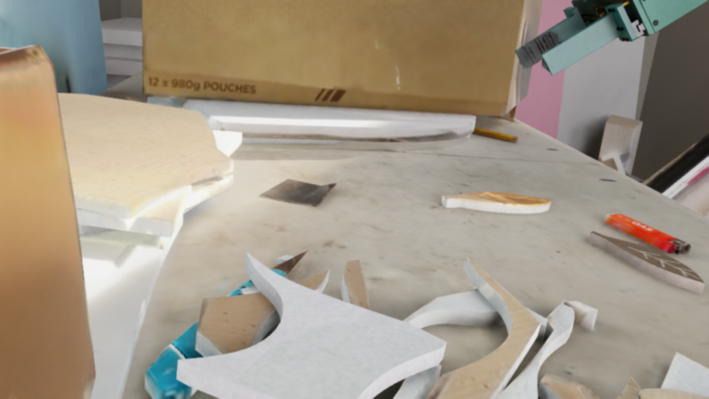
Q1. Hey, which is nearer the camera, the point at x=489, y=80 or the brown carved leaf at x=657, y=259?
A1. brown carved leaf at x=657, y=259

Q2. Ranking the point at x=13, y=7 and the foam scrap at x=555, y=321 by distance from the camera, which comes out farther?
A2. point at x=13, y=7

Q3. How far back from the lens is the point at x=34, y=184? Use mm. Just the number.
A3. 167

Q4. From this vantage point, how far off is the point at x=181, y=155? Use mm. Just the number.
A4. 516

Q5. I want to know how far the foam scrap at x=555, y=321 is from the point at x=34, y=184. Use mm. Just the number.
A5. 324

